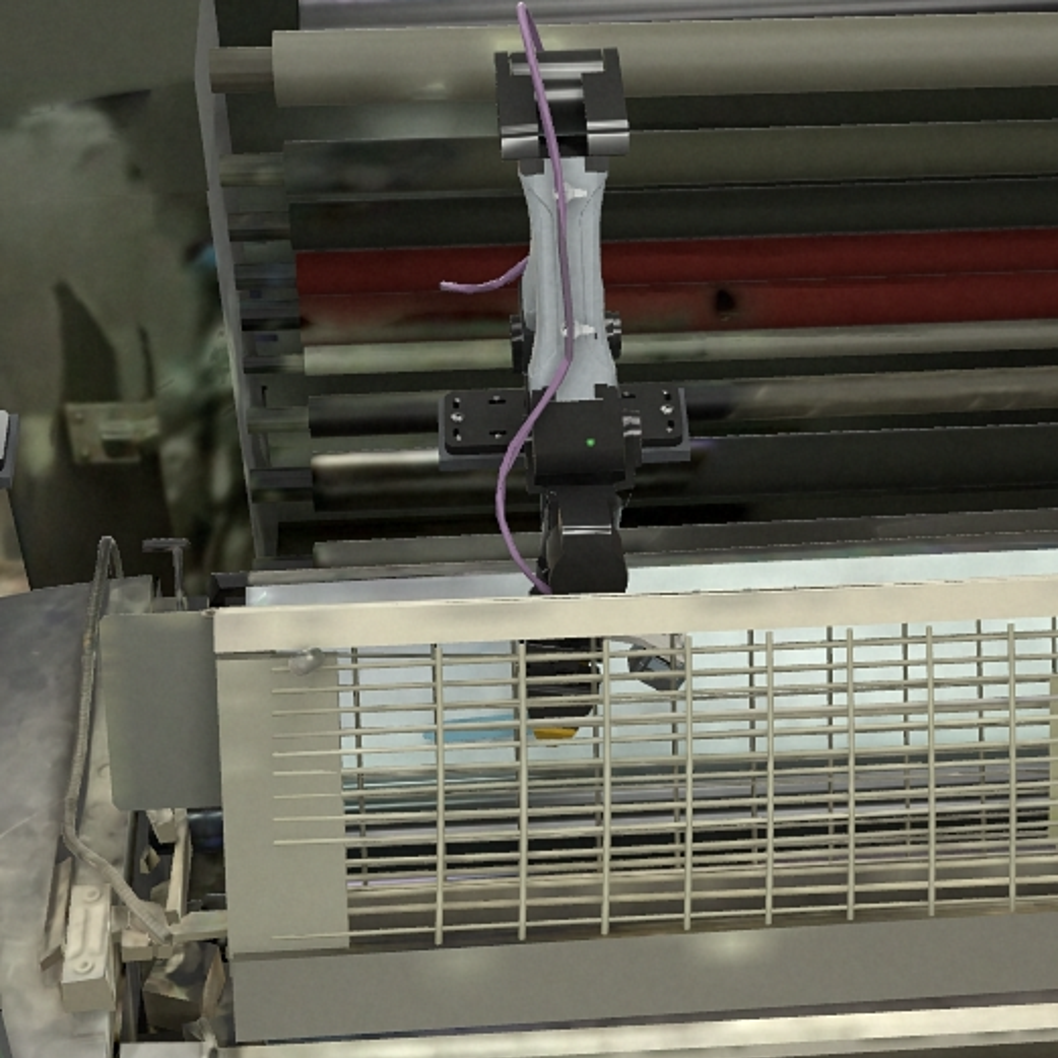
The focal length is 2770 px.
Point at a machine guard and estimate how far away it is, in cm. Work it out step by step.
Pixel: (293, 963)
Opposite edges: (828, 585), (848, 1002)
Size in pixels = √((848 − 828)² + (1002 − 585)²) = 417 px
Physical size ≈ 27.8 cm
Distance = focal length × physical size / size in pixels = 2770 × 27.8 / 417 = 184.7 cm
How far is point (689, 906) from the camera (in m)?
1.84
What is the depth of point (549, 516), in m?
2.06
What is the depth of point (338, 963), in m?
1.80
